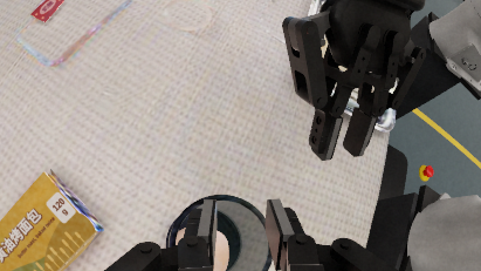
To reach the yellow box at (50, 216), the hand has to go left.
The arm's lateral step to align the jaws with the small red packet is 28 cm to the left.
The lateral move that lines the hand up with point (160, 112) is 9 cm to the left.
The forward distance from the fingertips along the tool axis to the yellow box at (50, 216) is 9 cm.
In gripper coordinates, the vertical delta from the gripper's pointing axis to the yellow box at (50, 216) is 7 cm down.
Compared with the jaws, point (76, 97) is off to the left.
